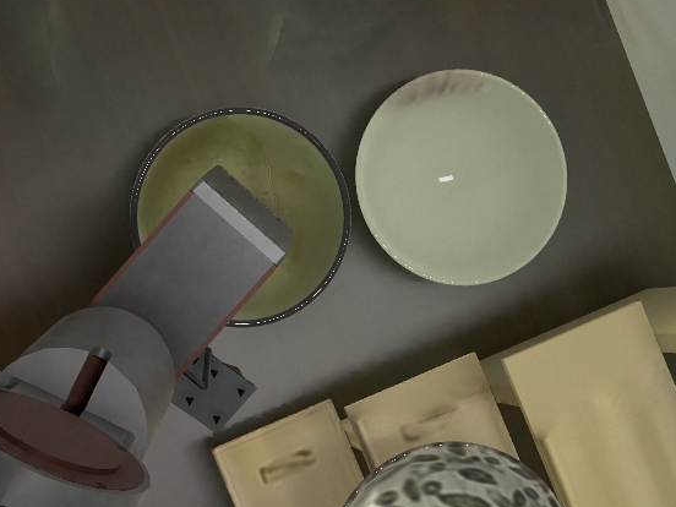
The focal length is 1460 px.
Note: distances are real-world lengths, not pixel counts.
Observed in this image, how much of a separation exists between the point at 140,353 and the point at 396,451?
0.244 meters

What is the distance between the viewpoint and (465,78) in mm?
776

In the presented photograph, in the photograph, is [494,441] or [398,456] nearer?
[398,456]

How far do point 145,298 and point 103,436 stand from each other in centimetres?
12.6

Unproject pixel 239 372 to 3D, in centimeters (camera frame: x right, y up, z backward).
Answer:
(-4.3, -5.3, -64.3)

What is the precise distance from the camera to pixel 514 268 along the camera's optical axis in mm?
768

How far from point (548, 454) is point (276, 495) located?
16.4 cm

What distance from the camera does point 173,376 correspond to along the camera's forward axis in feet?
1.720

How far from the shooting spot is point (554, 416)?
65.2 cm

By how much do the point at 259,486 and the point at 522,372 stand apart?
0.171 meters

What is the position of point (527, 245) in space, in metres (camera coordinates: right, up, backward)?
(0.101, 0.004, -0.782)

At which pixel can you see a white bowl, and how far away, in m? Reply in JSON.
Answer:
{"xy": [484, 211], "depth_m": 0.815}

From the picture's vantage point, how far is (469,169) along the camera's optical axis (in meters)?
0.819

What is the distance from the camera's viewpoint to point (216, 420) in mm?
633

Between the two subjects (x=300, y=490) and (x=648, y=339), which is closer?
(x=648, y=339)

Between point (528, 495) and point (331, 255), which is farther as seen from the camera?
point (331, 255)

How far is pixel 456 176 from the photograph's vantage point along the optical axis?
32.30 inches

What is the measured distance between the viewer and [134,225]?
744mm
